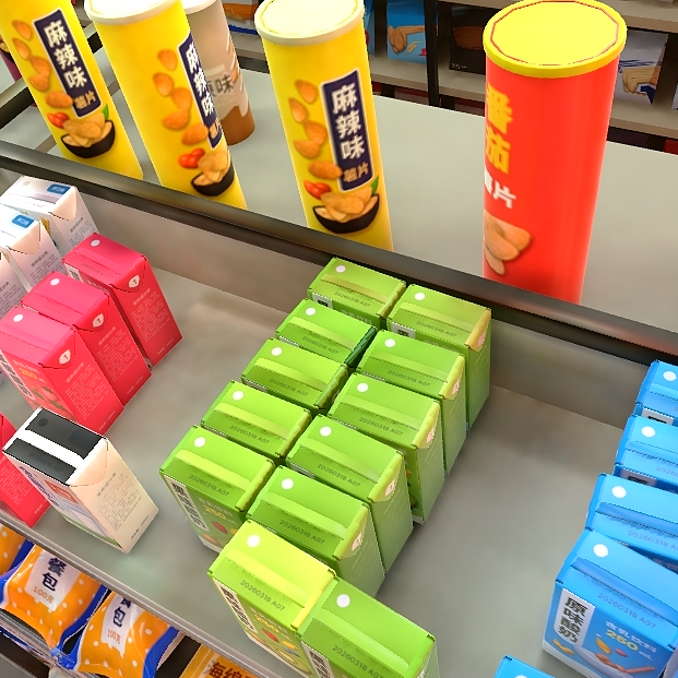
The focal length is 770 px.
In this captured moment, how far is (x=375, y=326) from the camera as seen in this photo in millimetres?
537

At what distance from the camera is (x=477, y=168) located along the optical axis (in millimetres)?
749

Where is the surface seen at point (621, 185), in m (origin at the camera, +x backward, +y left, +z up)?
(-0.707, -0.260, 0.142)

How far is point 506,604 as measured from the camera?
0.505m

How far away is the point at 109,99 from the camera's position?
0.739 metres

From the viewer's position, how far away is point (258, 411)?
0.501m

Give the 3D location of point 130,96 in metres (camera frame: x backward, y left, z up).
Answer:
(-0.609, 0.166, 0.193)

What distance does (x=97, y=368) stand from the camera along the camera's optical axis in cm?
60.4

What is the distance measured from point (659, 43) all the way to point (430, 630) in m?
1.515

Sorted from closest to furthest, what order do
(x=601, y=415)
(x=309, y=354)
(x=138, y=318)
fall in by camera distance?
(x=309, y=354) < (x=601, y=415) < (x=138, y=318)

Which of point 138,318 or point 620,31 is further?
point 138,318

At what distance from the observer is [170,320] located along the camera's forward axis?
66.9 cm

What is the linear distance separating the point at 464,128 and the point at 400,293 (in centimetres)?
31.1

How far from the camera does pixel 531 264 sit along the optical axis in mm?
556

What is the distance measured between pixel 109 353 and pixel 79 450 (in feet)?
0.426

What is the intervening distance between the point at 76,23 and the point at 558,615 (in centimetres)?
61.3

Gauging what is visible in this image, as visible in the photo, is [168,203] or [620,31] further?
[168,203]

